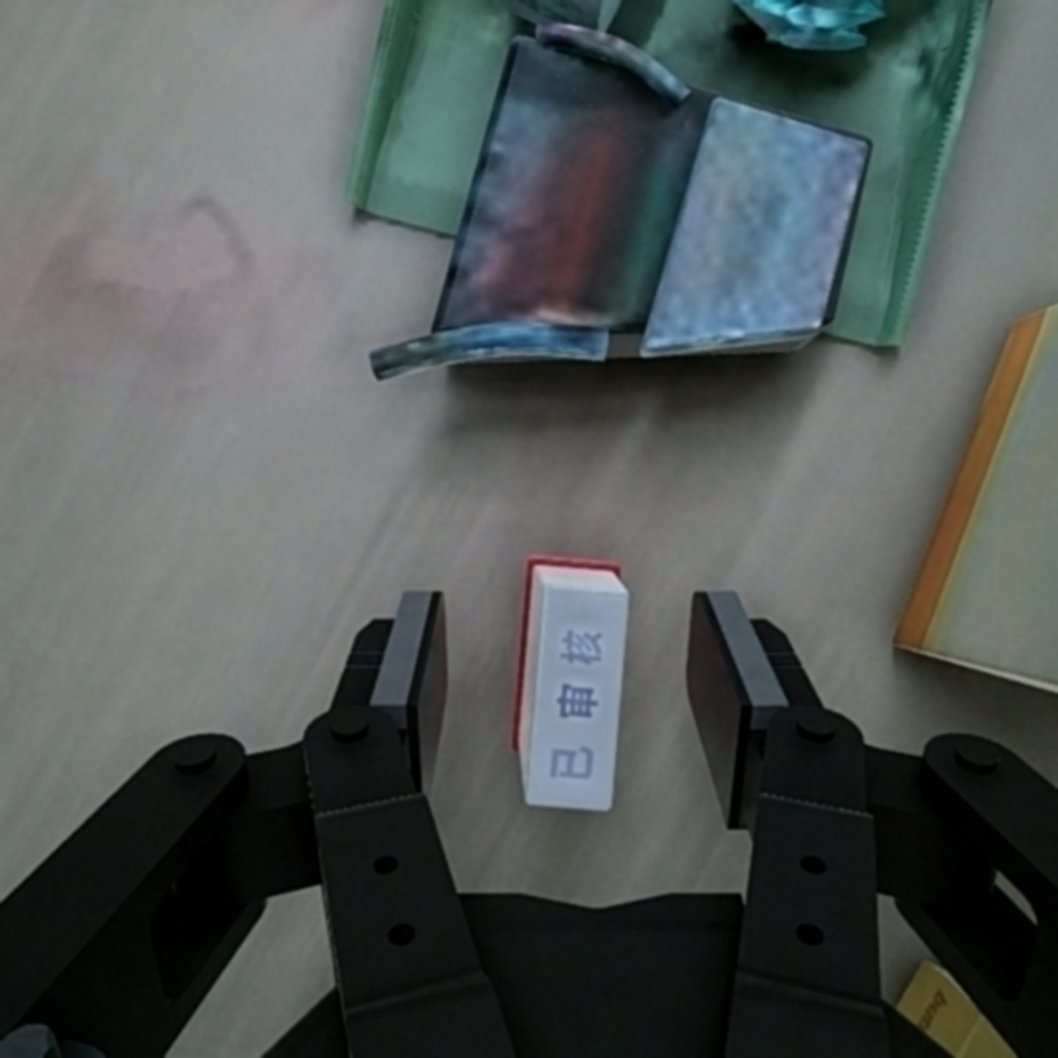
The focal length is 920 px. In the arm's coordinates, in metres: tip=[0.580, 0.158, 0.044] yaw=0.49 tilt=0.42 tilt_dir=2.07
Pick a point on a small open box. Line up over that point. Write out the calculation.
Small open box: at (690, 217)
Where the gripper would land: (565, 638)
Error right in the image ≈ 0.022 m
Error up in the image ≈ 0.079 m
Image right, in the arm's axes = (cos(yaw), sin(yaw)) = (cos(0.49), sin(0.49)) = (0.882, 0.471)
Image up, in the arm's axes = (-sin(yaw), cos(yaw)) = (-0.471, 0.882)
Move = error right × image right + error up × image up = 0.022 × (0.882, 0.471) + 0.079 × (-0.471, 0.882) = (-0.018, 0.080) m
Target = tip + move = (0.580, 0.158) + (-0.018, 0.080) = (0.562, 0.238) m
Length of the move = √((-0.018)² + 0.080²) = 0.082 m
Lined up to begin with (within 0.02 m)? 0.082 ≥ 0.02, so no
